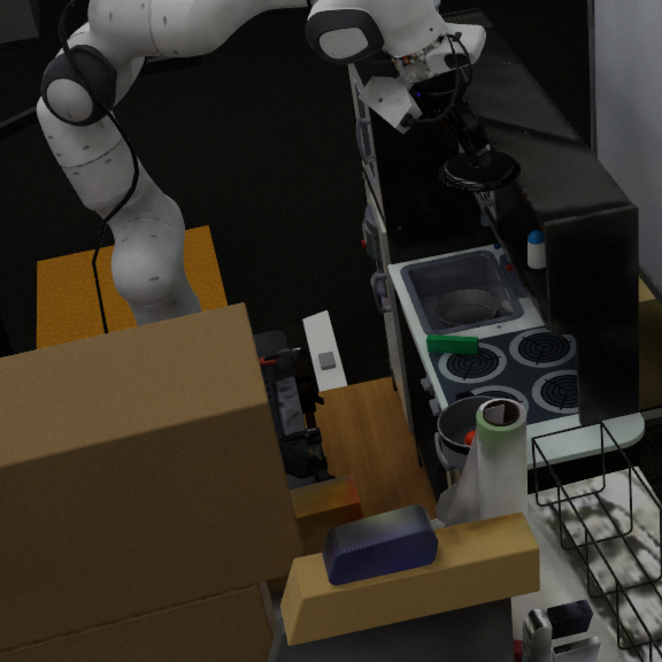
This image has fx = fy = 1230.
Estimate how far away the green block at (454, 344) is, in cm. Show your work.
Real span ≈ 9.3 cm
Endpoints: (426, 343), (479, 345)
Apparent span = √((479 − 426)² + (345 − 343)²) = 53 px
Depth = focal length × real span / apparent span = 1230 × 9.3 / 53 = 215.8 cm
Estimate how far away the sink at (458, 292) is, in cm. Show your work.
Real span ≈ 18.9 cm
Endpoints: (411, 302), (508, 282)
Apparent span = √((508 − 411)² + (302 − 282)²) = 99 px
Depth = focal length × real span / apparent span = 1230 × 18.9 / 99 = 234.8 cm
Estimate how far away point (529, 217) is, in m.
2.090
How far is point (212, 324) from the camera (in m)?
1.150
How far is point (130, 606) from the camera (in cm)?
112.9
